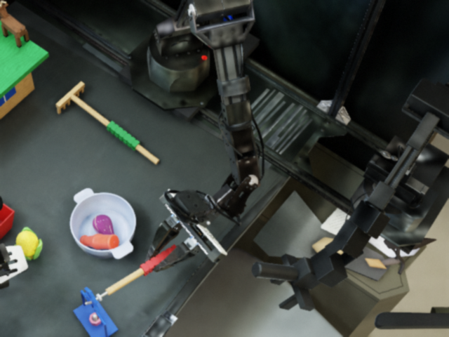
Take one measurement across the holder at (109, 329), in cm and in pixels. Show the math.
Physical size ~ 4.5 cm
Edges: (81, 322), (103, 307)
Apparent size = sqrt((103 - 81)**2 + (322 - 307)**2) = 27 px
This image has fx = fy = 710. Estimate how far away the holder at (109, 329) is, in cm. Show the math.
Distance from the camera = focal length * physical size / apparent size = 710 * 4.5 / 27 = 118.3 cm
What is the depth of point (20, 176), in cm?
139.6
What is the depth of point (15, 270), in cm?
117.5
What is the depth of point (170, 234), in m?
1.259
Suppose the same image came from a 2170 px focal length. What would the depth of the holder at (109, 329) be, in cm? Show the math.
Distance from the camera = focal length * physical size / apparent size = 2170 * 4.5 / 27 = 361.7 cm
